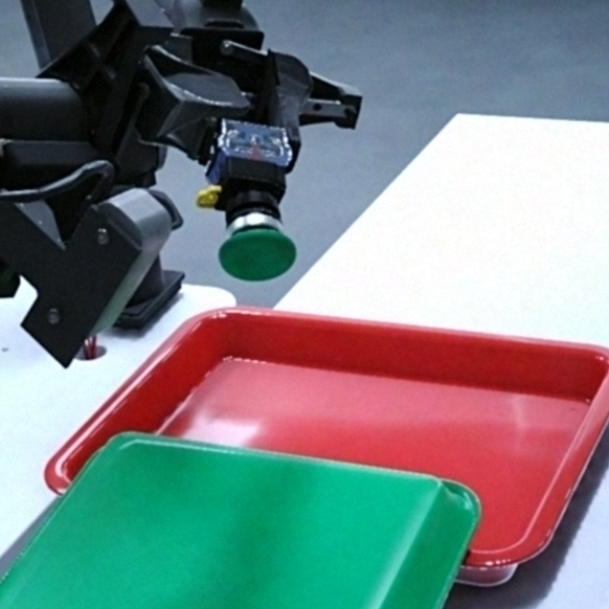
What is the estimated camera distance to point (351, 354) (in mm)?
1184

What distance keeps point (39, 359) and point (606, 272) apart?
42.7 centimetres

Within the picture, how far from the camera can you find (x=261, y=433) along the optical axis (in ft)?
3.677

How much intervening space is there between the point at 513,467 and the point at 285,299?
0.993 feet

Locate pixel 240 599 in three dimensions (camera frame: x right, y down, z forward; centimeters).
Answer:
(-3.3, 15.2, 88.5)

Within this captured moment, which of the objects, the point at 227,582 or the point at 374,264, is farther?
the point at 374,264

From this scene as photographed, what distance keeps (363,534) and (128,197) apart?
1.071ft

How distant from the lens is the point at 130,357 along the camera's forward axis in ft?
4.098

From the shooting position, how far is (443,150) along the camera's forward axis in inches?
60.76

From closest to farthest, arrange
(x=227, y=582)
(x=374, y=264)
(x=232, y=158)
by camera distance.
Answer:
(x=232, y=158) < (x=227, y=582) < (x=374, y=264)

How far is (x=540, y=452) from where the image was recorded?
1.069 m

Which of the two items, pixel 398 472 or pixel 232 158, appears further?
pixel 398 472

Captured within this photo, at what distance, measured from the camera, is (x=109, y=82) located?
0.688 meters

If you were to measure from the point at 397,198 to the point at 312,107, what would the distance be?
0.529 metres

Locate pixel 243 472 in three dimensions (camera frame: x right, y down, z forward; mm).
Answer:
(-35, 95, 972)

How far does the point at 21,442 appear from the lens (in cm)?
115.4

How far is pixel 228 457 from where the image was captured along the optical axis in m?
0.986
